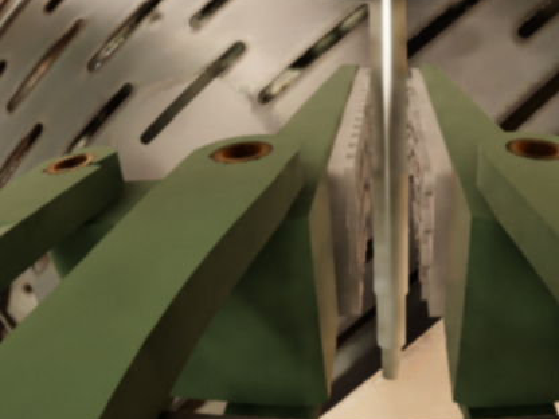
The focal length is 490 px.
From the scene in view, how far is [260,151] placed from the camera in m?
0.047

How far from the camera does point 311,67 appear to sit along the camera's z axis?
140 millimetres

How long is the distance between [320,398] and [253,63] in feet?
0.373

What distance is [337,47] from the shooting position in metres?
0.139

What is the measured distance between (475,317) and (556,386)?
1.4 centimetres

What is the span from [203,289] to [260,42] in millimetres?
128

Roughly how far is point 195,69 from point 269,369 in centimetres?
11.8

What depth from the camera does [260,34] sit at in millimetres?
144

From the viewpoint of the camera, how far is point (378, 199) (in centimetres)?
11.2

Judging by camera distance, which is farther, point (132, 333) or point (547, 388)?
point (547, 388)

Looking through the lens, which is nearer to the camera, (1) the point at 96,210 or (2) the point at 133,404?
(2) the point at 133,404

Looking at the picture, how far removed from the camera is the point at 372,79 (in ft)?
0.355

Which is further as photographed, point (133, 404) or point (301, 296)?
point (301, 296)

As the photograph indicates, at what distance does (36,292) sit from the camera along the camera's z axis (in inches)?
6.39

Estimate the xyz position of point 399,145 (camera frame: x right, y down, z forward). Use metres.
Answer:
(0.027, -0.015, 0.108)

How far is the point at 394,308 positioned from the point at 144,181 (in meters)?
0.078

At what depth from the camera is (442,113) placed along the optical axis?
0.069 m

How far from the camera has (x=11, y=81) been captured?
0.167m

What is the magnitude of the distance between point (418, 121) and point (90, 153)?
0.050 m

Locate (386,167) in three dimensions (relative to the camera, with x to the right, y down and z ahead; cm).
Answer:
(2.4, -1.0, 10.9)

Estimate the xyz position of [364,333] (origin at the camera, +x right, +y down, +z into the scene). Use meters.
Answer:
(0.024, 0.036, 0.135)
